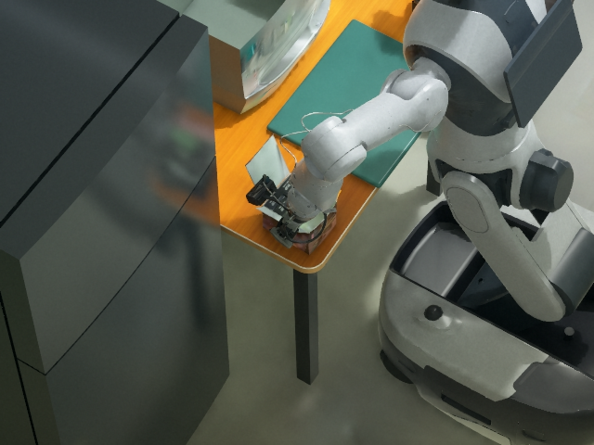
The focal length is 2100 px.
Does the spot at pixel 479,262 appear deeper in the image than the spot at pixel 68,112?
1: Yes
2: No
-> 1
How much distance separates the camera from the spot at pixel 10,152?
1: 8.77 metres
2: 18.76 metres
3: 4.10 metres
4: 40.15 metres
-> 3
Which lies at the greater depth: the spot at pixel 359,265 or the spot at pixel 207,247?
1: the spot at pixel 359,265
2: the spot at pixel 207,247
-> 1
Looking at this photo, what's the depth of the spot at pixel 386,12?
1: 2.60 metres
2: 5.29 metres
3: 10.76 metres
4: 21.90 metres
-> 2
What's the depth of the spot at pixel 471,188 in this frame?
1: 2.49 metres
2: 9.61 metres
3: 4.89 metres
4: 1.27 metres
-> 3
